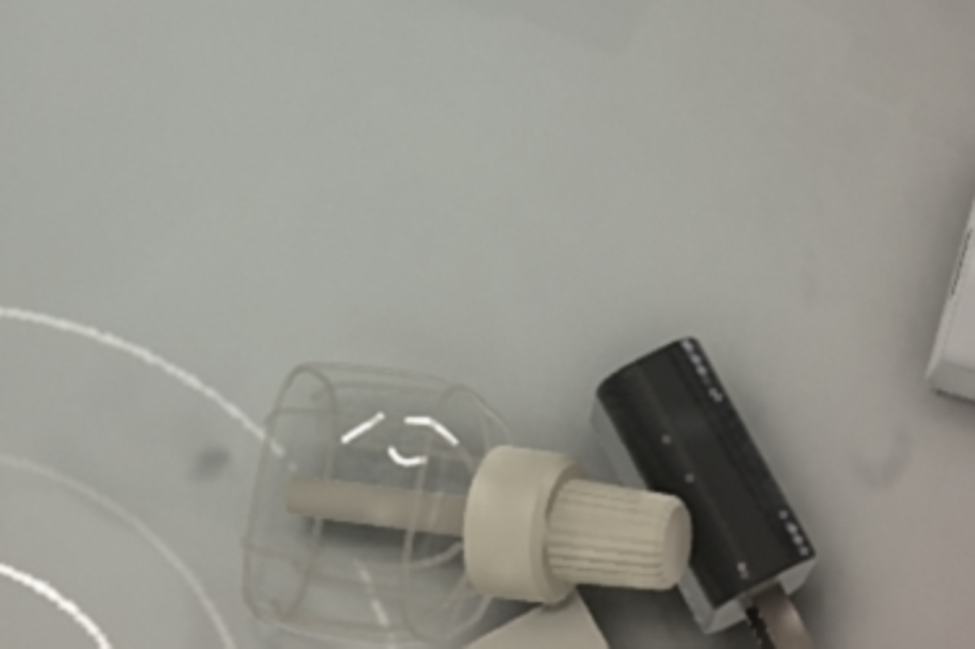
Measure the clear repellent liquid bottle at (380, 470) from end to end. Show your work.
Physical span ≈ 4.6 cm
Edges: (354, 640), (396, 370)
Span in pixels = √((396 - 354)² + (640 - 370)²) = 273 px
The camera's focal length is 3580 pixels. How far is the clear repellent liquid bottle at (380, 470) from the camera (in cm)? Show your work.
Depth = focal length · physical span / span in pixels = 3580 · 4.6 / 273 = 60.3 cm
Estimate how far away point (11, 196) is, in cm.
64.8
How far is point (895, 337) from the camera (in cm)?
63.8
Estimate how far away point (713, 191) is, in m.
0.646
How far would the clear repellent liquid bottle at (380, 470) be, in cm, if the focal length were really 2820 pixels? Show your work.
Depth = focal length · physical span / span in pixels = 2820 · 4.6 / 273 = 47.5 cm
